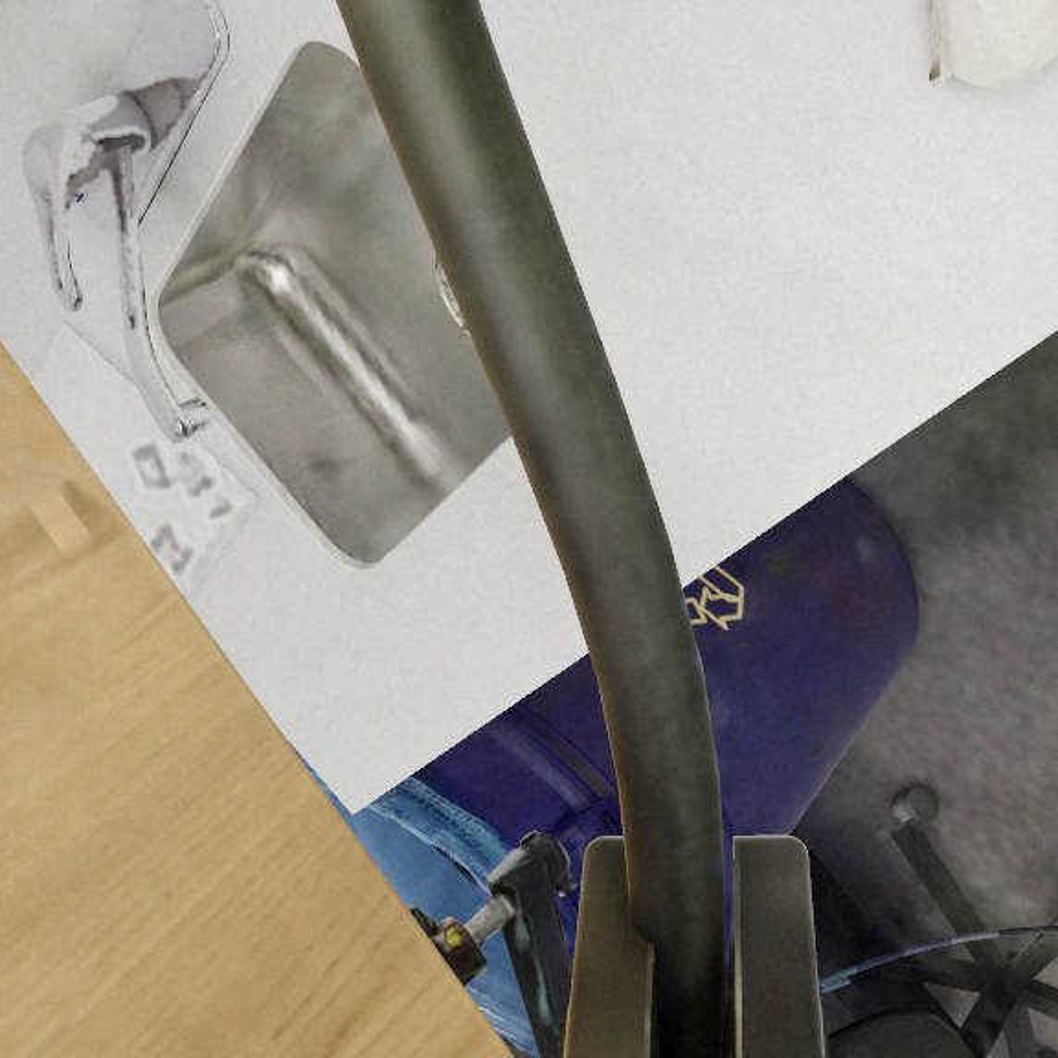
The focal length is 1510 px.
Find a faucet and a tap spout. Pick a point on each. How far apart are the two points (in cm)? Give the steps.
Faucet: at (155, 59), depth ≈ 98.3 cm
Tap spout: at (180, 419), depth ≈ 94.5 cm
Gap across the image ≈ 24.0 cm
Depth gap = 98.3 - 94.5 = 3.8 cm
Straight-line distance = √(gap across the image² + depth gap²) = √(24.0² + 3.8²) = 24.3 cm
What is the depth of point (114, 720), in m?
0.305
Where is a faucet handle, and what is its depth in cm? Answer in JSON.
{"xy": [48, 157], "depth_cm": 95.8}
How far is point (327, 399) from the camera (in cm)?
126.7
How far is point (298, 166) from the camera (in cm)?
116.3
